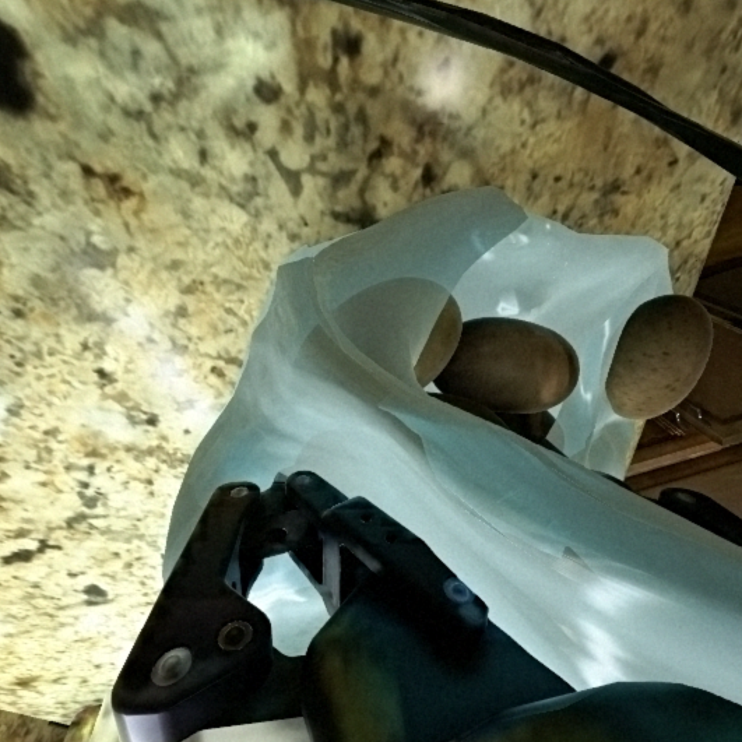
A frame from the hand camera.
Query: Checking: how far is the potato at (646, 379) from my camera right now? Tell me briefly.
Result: The camera sees the potato at (646, 379) at a depth of 0.168 m.
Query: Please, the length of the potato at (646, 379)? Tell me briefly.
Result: End to end, the potato at (646, 379) spans about 0.068 m.
